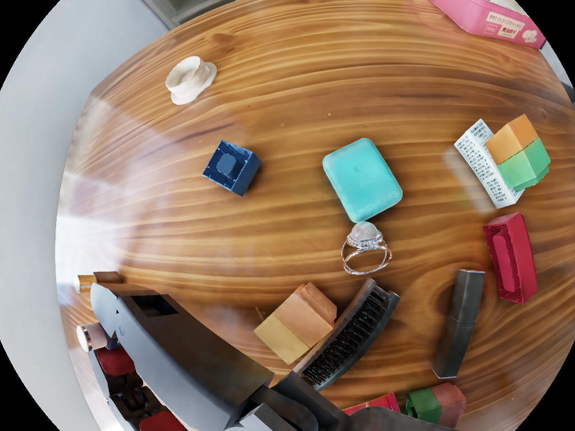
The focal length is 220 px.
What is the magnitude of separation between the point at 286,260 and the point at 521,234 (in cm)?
17.6

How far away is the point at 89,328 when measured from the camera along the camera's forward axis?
0.096 metres

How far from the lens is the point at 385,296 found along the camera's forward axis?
0.122 m

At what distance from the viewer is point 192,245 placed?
175mm

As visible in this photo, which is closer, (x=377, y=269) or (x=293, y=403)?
(x=293, y=403)

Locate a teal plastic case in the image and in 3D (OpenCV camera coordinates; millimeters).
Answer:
(361,195), at (47, -13, 130)

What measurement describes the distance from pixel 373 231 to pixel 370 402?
0.430 ft

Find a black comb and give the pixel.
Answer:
(351, 357)

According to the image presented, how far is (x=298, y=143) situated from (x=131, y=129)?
0.242 metres

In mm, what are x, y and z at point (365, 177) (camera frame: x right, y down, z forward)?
(50, -25, 131)

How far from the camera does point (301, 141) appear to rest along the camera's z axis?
0.540 feet

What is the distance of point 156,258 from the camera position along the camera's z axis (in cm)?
18.3

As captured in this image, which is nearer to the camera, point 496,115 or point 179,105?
point 496,115

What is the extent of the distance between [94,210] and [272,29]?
348mm

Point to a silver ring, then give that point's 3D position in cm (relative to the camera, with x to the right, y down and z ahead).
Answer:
[361, 234], at (4.4, 1.1, 12.3)

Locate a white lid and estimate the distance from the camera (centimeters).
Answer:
(179,78), 21.1 centimeters

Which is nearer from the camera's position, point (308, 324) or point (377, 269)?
point (308, 324)

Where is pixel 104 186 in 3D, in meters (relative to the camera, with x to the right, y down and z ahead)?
(-0.260, -0.042, 0.228)

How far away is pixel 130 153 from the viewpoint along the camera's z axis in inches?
8.66

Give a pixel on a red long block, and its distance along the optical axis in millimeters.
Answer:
(501,241), 98 millimeters

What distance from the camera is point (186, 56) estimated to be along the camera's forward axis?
0.750 feet

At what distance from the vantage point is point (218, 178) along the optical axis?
0.559 ft
